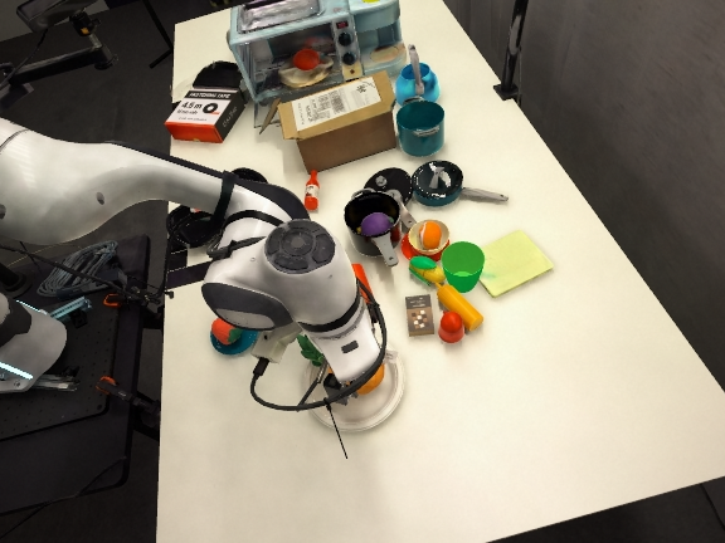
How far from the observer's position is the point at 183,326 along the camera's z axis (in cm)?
94.5

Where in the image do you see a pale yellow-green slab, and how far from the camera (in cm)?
(526, 263), 88.1 cm

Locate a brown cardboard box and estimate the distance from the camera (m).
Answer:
(335, 137), 1.062 m

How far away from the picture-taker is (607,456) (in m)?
0.685

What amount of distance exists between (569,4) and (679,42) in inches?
16.78

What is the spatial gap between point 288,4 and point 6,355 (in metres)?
1.051

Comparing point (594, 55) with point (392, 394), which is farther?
point (594, 55)

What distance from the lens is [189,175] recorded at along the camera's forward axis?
535mm

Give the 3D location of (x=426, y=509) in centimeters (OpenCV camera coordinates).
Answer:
(9.5, 35.5, 68.6)

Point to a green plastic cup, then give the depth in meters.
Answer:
[456, 257], 0.876 meters

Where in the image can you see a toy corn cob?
(417, 265)

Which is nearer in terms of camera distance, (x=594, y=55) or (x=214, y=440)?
(x=214, y=440)

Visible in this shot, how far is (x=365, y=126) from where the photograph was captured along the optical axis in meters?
1.059

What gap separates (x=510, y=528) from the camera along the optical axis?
65.5cm

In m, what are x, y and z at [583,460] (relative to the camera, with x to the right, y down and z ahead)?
(0.329, 0.282, 0.687)

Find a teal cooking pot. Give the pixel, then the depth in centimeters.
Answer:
(429, 131), 102.4 centimeters

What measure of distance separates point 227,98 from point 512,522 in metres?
1.199

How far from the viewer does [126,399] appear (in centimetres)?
87.6

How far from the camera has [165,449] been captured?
2.642ft

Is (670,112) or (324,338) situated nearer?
(324,338)

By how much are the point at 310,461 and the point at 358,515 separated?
0.113 meters

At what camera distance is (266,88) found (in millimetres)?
1292
